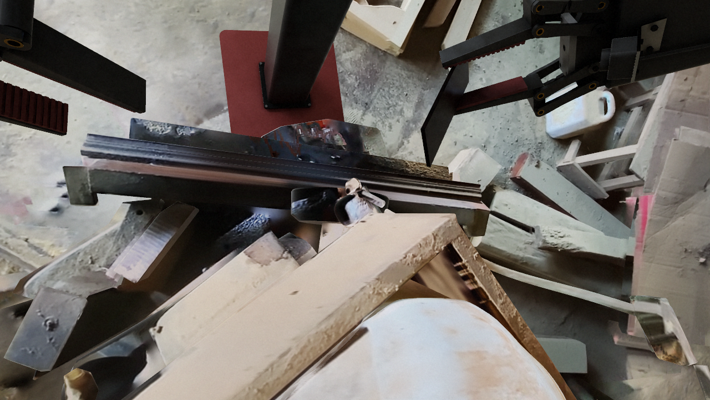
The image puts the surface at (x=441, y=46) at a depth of 1.77 m.
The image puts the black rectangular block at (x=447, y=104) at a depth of 0.33 m.
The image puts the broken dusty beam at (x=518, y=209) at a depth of 1.65 m.
